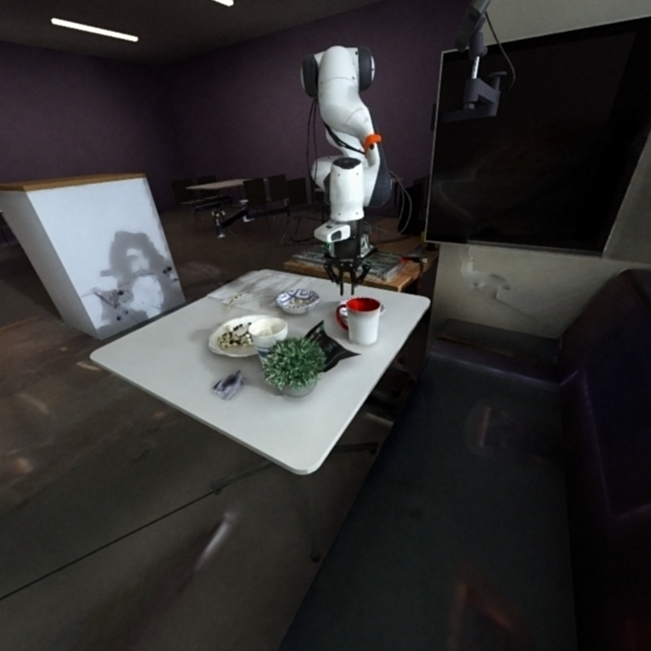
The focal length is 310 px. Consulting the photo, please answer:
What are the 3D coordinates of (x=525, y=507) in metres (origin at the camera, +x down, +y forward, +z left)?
(0.401, 0.672, -0.441)

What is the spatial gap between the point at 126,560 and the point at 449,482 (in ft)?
3.749

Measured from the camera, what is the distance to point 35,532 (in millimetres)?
1159

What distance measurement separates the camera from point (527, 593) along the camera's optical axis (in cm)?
54.2

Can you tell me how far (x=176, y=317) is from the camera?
40.89 inches

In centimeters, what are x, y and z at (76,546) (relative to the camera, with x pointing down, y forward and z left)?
(81.1, 111.0, 91.3)

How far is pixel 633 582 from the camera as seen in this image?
45.9cm

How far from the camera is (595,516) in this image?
1.926 feet

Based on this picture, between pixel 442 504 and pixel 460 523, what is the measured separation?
48 millimetres

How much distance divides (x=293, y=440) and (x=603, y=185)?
3.954 ft

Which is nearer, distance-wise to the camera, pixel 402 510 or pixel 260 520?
pixel 402 510

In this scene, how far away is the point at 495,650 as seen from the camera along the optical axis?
1.579 feet

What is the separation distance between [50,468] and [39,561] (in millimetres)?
454

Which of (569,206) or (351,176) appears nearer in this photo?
(351,176)

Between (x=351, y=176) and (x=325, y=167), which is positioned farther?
(x=325, y=167)

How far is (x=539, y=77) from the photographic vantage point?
947 mm

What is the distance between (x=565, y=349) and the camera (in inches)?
43.18
